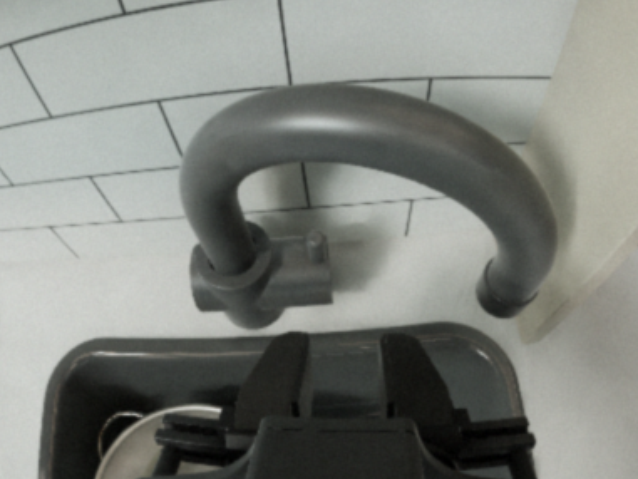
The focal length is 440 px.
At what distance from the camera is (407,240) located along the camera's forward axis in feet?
0.765

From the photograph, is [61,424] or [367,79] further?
[61,424]

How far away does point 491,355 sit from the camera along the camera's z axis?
19.1 cm

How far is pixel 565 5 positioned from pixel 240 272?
157 mm

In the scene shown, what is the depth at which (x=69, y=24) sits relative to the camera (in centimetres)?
11.4

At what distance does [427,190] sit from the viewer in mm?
199

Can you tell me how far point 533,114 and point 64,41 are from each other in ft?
0.583

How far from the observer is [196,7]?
11.5 centimetres

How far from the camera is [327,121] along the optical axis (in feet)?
0.299

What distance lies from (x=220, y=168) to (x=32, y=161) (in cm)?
12.0

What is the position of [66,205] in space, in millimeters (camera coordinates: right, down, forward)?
(-129, -14, 198)

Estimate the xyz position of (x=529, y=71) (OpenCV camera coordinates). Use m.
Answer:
(0.076, -0.060, 0.137)

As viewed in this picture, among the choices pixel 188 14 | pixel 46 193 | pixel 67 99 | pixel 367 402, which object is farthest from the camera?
pixel 367 402

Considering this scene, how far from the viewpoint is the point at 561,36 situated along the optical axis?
12.2 cm

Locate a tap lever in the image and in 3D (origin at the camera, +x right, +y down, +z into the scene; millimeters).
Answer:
(319, 283), at (0, 19, 185)

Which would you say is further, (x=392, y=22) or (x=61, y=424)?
(x=61, y=424)

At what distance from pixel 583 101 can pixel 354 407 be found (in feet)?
0.654

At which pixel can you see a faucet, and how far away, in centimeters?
(531, 226), 10.0 centimeters

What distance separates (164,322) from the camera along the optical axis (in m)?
0.220
